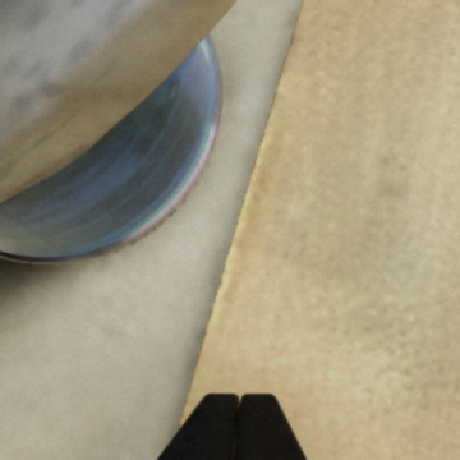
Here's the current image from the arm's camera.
The separation between the fingertips and the surface at column 419, row 137 measures 2.5 inches.
The displacement from the fingertips to the surface at column 42, row 104 in the end-effector frame is 0.9 inches left, 1.5 inches up and 0.5 inches forward.
